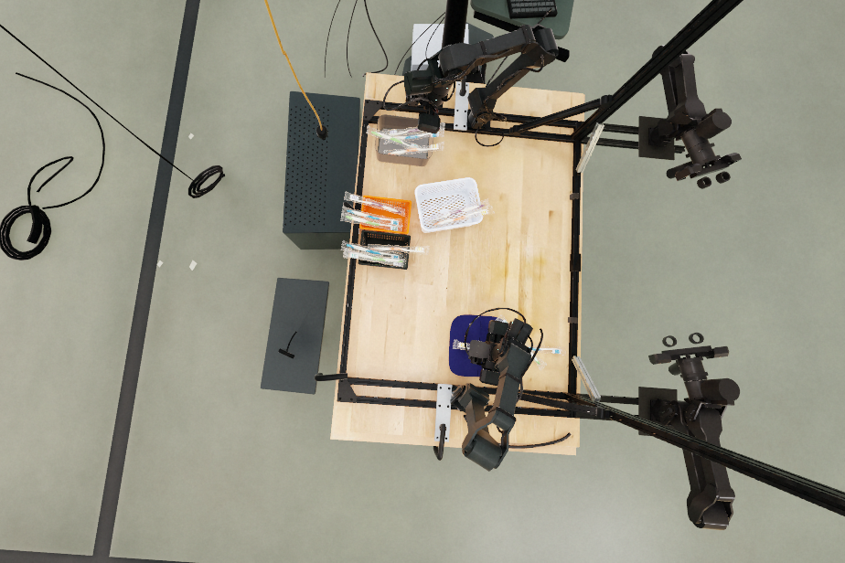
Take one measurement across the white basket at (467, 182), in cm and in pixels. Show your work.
Physical size ≈ 20.6 cm
Edge pixels: (418, 209), (480, 199)
Apparent size = sqrt((480 - 418)^2 + (209 - 199)^2) = 63 px
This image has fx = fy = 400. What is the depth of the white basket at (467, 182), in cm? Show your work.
Depth = focal length * physical size / apparent size = 400 * 20.6 / 63 = 130.8 cm
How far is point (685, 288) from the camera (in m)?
2.145
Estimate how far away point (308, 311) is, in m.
1.646
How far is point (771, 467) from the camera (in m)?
0.639
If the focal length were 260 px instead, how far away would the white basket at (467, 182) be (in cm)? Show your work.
Depth = focal length * physical size / apparent size = 260 * 20.6 / 63 = 85.0 cm
